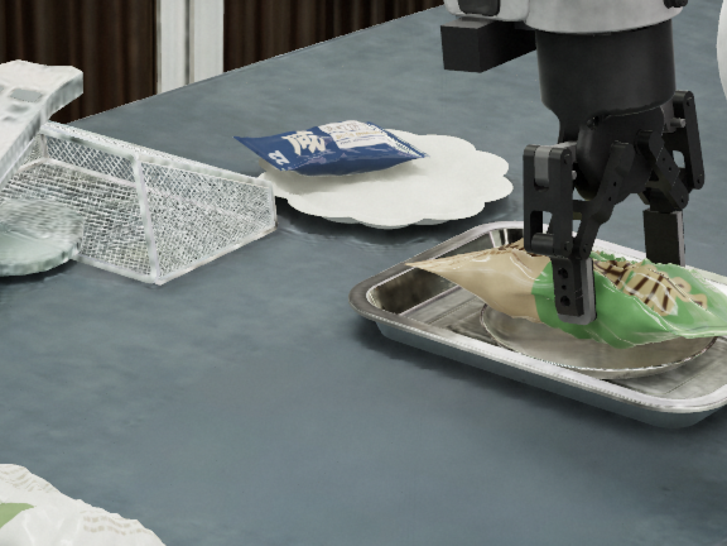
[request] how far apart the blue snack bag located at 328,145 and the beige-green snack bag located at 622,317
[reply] ~0.3 m
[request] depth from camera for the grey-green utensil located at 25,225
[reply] ~1.9 m
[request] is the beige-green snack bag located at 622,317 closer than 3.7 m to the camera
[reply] yes
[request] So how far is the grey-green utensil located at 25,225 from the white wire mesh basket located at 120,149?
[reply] ~0.1 m
